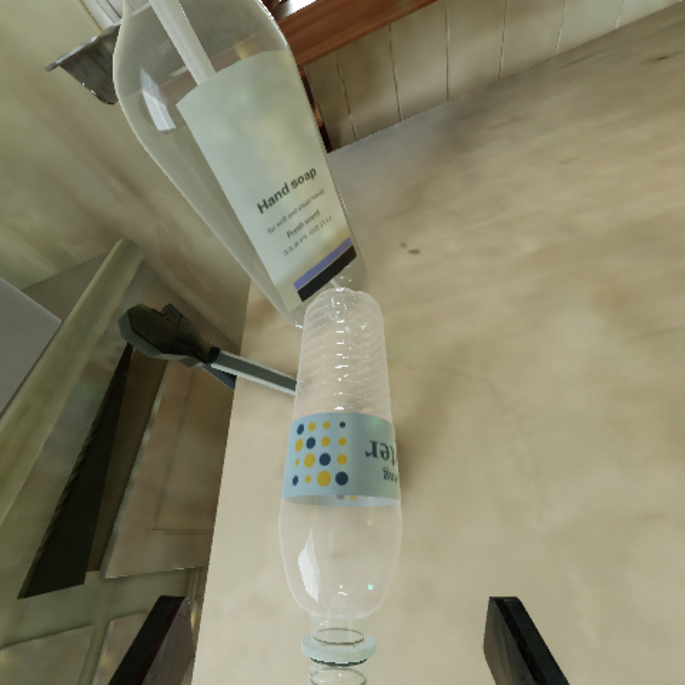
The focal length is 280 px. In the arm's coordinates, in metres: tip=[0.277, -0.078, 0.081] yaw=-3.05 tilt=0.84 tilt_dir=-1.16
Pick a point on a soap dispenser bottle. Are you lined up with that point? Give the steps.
Soap dispenser bottle: pixel (278, 186)
Where the gripper would land if lowered vertically: (360, 568)
Gap right in the image ≈ -0.020 m
Gap up in the image ≈ 0.170 m
Image right, in the arm's axes = (cos(yaw), sin(yaw)) = (cos(-3.05), sin(-3.05)) = (-0.996, -0.091)
Image up, in the arm's axes = (-sin(yaw), cos(yaw)) = (0.091, -0.996)
Move = gap right × image right + gap up × image up = -0.020 × (-0.996, -0.091) + 0.170 × (0.091, -0.996) = (0.035, -0.168) m
Goal = tip + move = (0.277, -0.078) + (0.035, -0.168) = (0.312, -0.246) m
Distance to move = √(0.035² + (-0.168)²) = 0.172 m
Lined up (within 0.02 m)? 0.172 ≥ 0.02, so no
